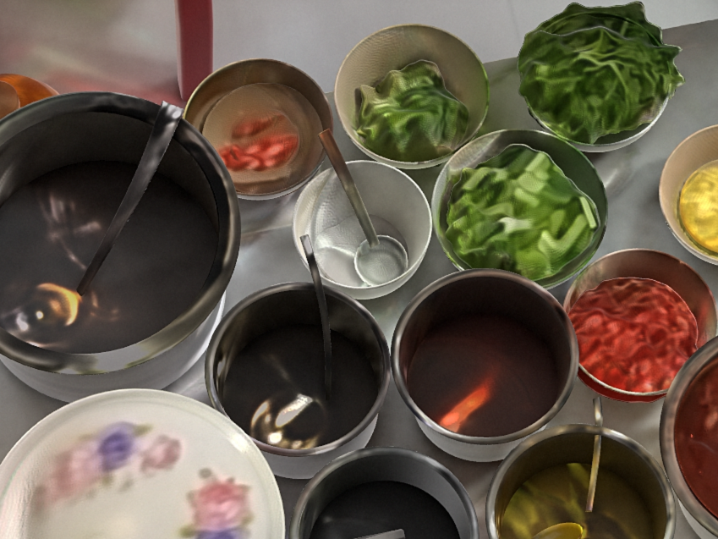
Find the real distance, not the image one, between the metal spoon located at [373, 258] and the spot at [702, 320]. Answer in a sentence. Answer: The distance is about 0.3 metres.
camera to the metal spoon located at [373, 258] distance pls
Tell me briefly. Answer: 2.9 metres or so.
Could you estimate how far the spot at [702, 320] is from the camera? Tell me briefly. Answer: 2.9 metres.
